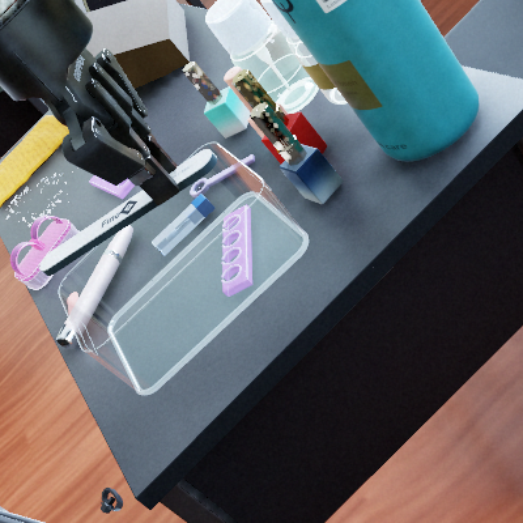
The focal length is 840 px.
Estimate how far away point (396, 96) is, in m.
0.568
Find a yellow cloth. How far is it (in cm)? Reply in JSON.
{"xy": [42, 141], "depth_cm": 117.8}
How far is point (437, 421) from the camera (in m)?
1.372
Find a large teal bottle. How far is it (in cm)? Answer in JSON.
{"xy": [424, 80], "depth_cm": 56.3}
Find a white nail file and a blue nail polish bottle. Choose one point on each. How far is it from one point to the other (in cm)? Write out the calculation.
White nail file: at (134, 205), depth ≈ 64.3 cm
Blue nail polish bottle: at (319, 183), depth ≈ 64.5 cm
Gap in the image plane ≈ 14.4 cm
Depth gap = 64.5 - 64.3 = 0.2 cm
Distance = √(gap in the image plane² + depth gap²) = √(14.4² + 0.2²) = 14.4 cm
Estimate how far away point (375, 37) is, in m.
0.542
